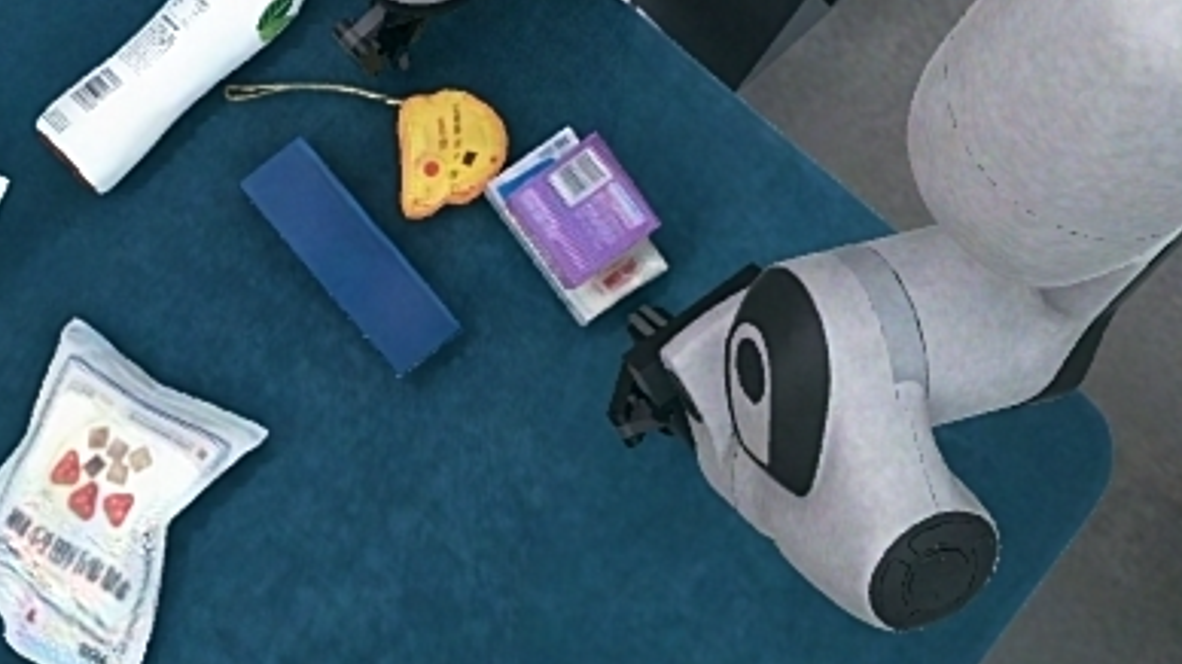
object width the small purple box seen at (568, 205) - 7.1 centimetres.
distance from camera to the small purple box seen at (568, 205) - 111.7 centimetres.
